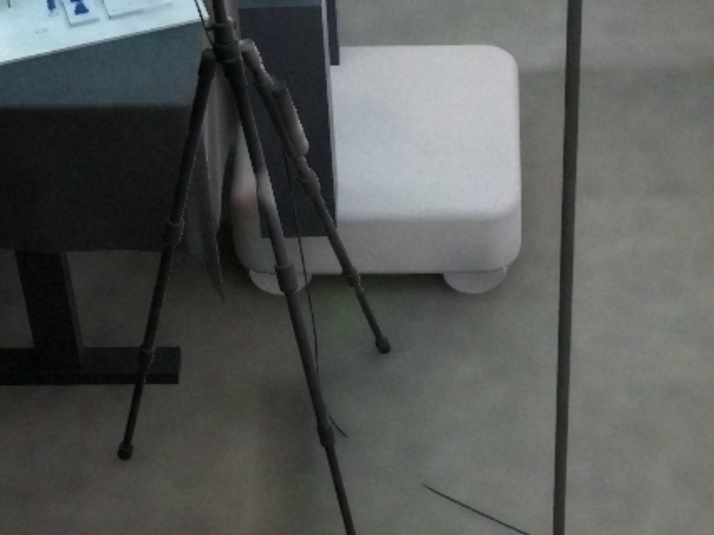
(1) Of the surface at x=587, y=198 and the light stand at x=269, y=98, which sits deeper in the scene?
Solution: The surface at x=587, y=198.
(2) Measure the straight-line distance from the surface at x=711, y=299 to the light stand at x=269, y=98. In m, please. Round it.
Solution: About 1.1 metres.
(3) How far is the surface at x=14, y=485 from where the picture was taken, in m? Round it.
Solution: About 4.0 metres.
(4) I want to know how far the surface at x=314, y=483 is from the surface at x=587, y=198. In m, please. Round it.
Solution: About 0.9 metres.
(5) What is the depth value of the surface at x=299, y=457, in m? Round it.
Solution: About 4.0 metres.
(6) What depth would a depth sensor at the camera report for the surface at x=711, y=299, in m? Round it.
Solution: About 4.2 metres.
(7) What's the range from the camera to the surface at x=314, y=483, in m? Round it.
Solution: About 3.9 metres.
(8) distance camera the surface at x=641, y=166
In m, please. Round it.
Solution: About 4.5 metres.
